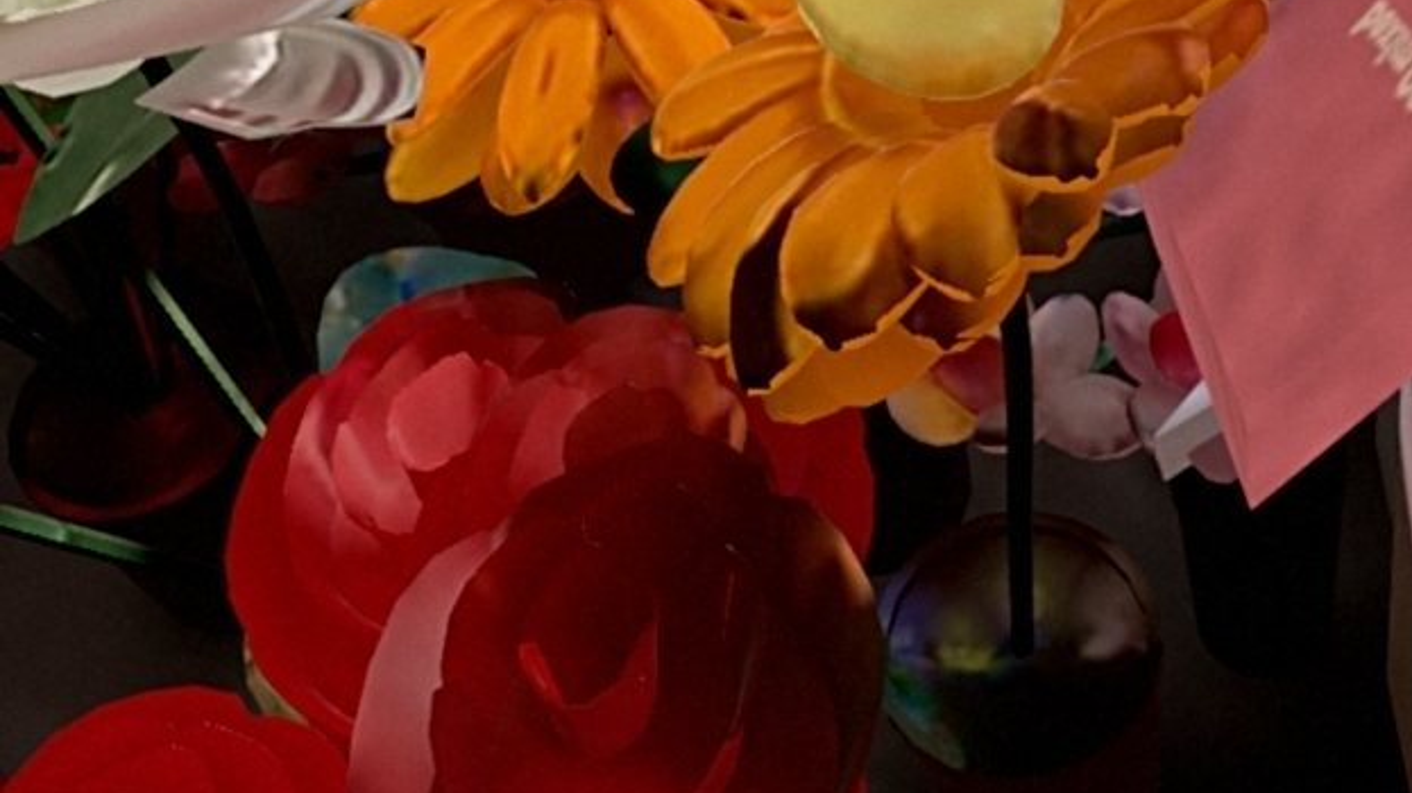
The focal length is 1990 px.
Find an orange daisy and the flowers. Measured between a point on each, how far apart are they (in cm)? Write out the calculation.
Orange daisy: pixel (925, 227), depth ≈ 20.2 cm
Flowers: pixel (628, 787), depth ≈ 19.5 cm
Gap across the image ≈ 6.2 cm
Depth gap = 20.2 - 19.5 = 0.7 cm
Straight-line distance = √(gap across the image² + depth gap²) = √(6.2² + 0.7²) = 6.2 cm
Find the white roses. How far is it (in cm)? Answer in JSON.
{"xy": [205, 32], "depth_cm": 21.6}
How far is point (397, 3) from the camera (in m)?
0.316
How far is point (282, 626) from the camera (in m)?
0.251
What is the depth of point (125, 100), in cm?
29.7
